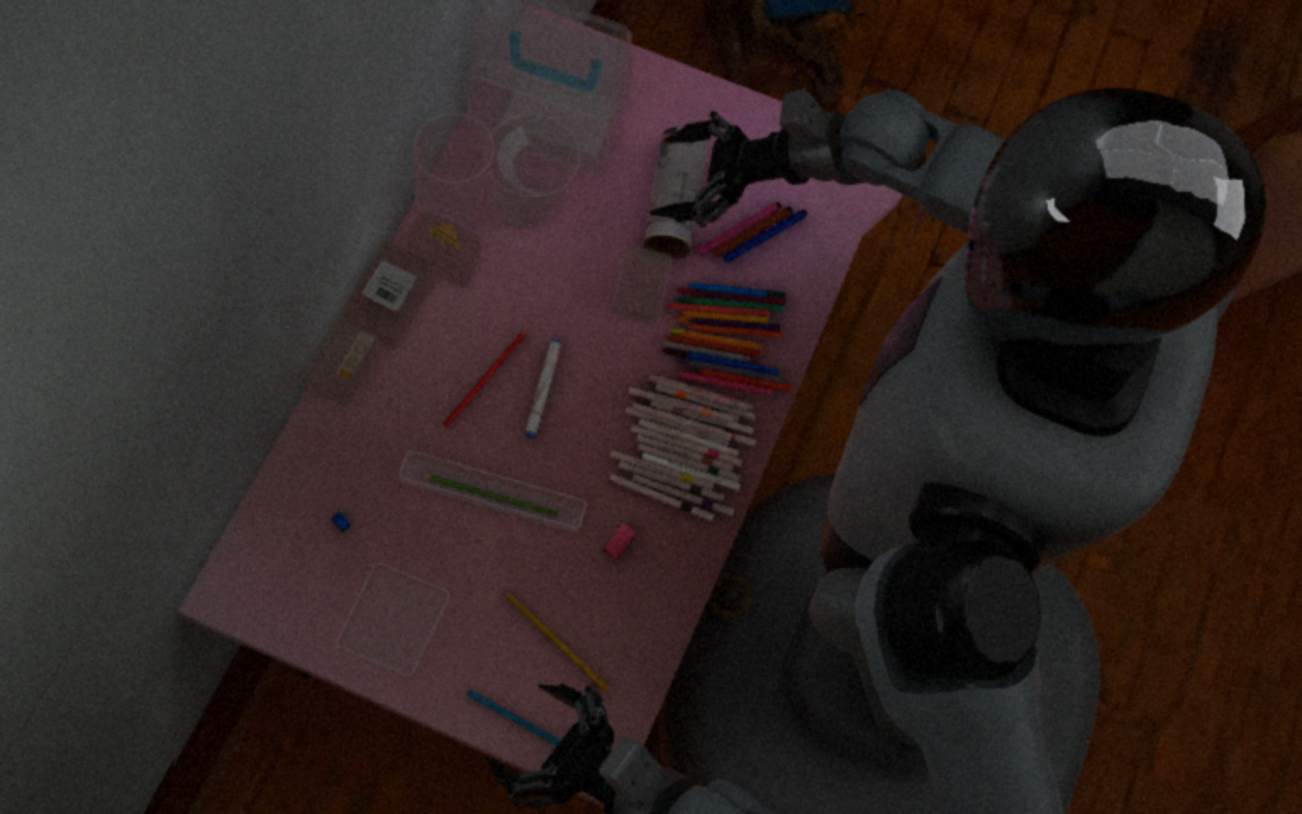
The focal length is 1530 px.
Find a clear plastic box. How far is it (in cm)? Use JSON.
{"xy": [380, 635], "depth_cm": 174.9}
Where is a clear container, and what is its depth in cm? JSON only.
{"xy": [524, 197], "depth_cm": 185.4}
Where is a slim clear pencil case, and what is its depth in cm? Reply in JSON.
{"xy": [472, 477], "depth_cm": 183.1}
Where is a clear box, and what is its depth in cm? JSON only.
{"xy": [336, 372], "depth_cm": 182.0}
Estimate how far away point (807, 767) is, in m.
1.96
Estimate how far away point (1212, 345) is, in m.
1.16
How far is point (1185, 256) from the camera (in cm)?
91.6
